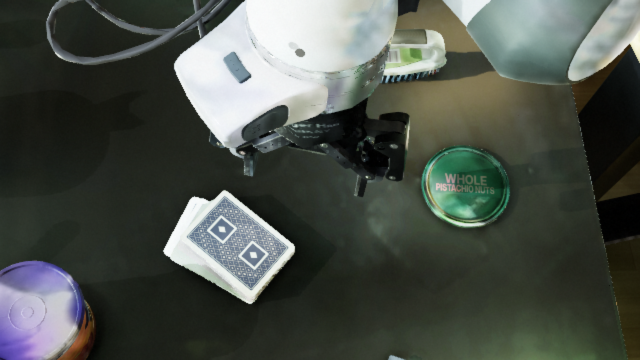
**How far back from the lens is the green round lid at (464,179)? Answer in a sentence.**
Judging by eye, the green round lid at (464,179) is 760 mm from the camera.

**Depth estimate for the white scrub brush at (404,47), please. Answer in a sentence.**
The distance from the camera to the white scrub brush at (404,47) is 754 mm.

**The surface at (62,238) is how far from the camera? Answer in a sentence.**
Judging by eye, the surface at (62,238) is 712 mm from the camera.

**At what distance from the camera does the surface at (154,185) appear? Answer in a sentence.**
The surface at (154,185) has a depth from the camera of 739 mm.

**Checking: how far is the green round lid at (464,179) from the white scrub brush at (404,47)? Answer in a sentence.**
A straight line from the green round lid at (464,179) to the white scrub brush at (404,47) would be 144 mm long.

